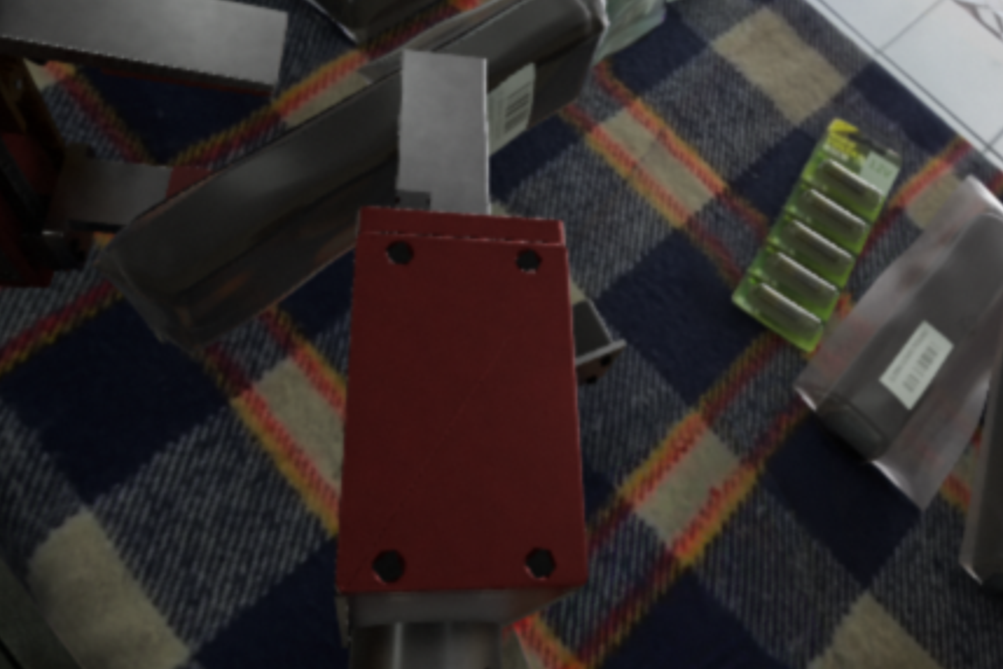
- object width the green battery card at column 817, row 251: 4.9 centimetres
- measured distance the green battery card at column 817, row 251 to the bagged remote at column 887, row 403: 8.9 centimetres
- the green battery card at column 817, row 251 depth from viewpoint: 43.6 centimetres
